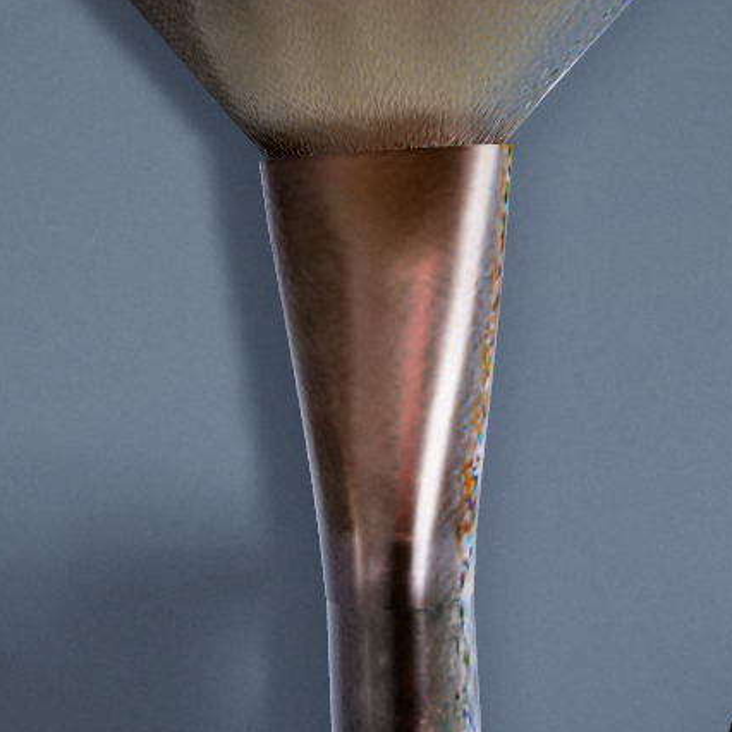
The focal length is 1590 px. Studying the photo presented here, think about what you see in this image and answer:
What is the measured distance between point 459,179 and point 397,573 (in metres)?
0.036

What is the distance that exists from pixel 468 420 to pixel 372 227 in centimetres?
2.0

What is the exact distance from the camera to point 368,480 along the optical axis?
0.479 feet

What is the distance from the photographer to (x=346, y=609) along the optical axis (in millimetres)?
148

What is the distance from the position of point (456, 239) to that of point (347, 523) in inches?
1.10

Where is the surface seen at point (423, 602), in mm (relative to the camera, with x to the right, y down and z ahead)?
(5, 22, 146)

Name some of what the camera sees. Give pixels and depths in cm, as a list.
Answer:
- fan-shaped brush (385, 64): 14.1 cm

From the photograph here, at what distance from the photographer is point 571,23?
140 mm

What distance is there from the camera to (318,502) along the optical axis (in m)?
0.151

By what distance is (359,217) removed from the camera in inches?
5.76

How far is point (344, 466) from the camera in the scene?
0.147m

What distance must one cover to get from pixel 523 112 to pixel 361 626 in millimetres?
49

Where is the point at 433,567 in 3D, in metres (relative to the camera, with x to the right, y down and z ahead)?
(0.006, 0.019, 0.146)

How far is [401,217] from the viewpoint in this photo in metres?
0.146

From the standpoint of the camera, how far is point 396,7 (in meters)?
0.138
